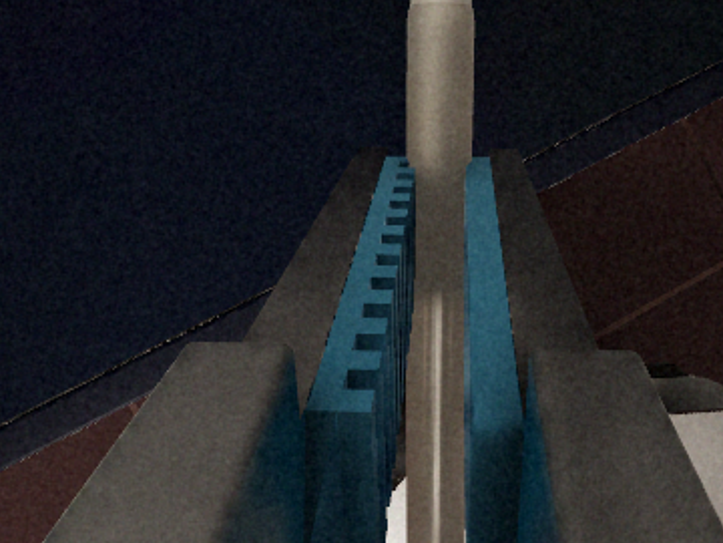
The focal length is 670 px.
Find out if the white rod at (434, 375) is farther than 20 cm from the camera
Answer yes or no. No
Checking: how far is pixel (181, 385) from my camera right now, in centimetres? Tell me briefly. That's 3.5 cm.
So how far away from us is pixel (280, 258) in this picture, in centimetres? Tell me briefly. It's 21.3 cm away.
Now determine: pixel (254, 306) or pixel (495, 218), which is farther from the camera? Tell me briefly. Pixel (254, 306) is further away.
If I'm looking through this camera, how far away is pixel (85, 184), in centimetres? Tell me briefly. The depth is 21.1 cm.
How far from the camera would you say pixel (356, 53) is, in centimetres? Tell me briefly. Looks like 21.1 cm.
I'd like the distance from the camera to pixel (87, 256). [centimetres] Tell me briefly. 21.2 cm, roughly.
